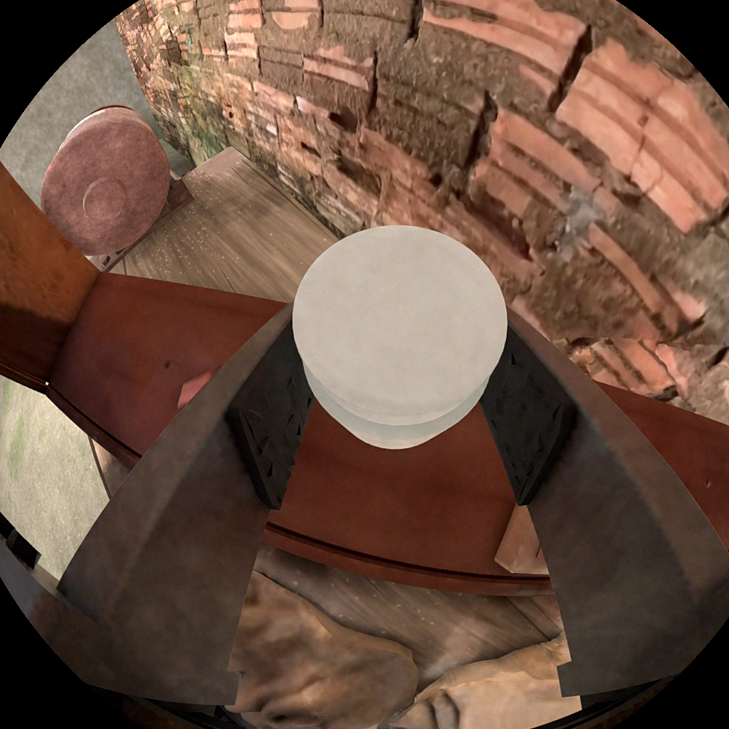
Give me the difference in range between pixel (504, 165) and pixel (300, 563), the first being farther. (in cm)
14.7 cm.
Pixel (340, 558) vs the faded red motor near (121, 192), which is nearer the lens?
Pixel (340, 558).
What depth does the camera see pixel (213, 305) at, in cm?
16.3 cm.
the depth at pixel (307, 48), in cm?
31.8 cm.
